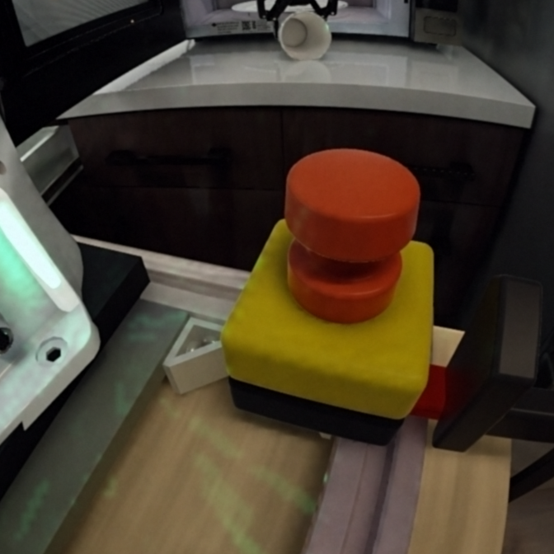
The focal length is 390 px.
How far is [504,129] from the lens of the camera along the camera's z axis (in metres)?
0.494

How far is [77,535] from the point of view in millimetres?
141

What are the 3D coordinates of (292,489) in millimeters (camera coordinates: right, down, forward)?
(10, 101, 166)

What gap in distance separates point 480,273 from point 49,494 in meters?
0.791

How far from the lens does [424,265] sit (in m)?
0.139

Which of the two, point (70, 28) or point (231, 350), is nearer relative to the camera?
point (231, 350)

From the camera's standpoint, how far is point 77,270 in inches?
7.23

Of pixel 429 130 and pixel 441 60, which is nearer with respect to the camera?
pixel 429 130

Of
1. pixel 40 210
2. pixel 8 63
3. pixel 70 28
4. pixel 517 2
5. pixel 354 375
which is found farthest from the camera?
pixel 517 2

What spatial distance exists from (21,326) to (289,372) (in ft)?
0.391

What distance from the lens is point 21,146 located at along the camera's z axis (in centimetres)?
77.6

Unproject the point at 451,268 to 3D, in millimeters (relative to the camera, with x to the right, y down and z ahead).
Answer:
(344, -13, 710)

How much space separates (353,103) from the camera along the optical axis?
0.503m

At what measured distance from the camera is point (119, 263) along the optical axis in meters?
0.195

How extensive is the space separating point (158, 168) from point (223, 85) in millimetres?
203

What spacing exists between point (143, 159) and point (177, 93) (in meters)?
0.126

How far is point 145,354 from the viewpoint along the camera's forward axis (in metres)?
0.177

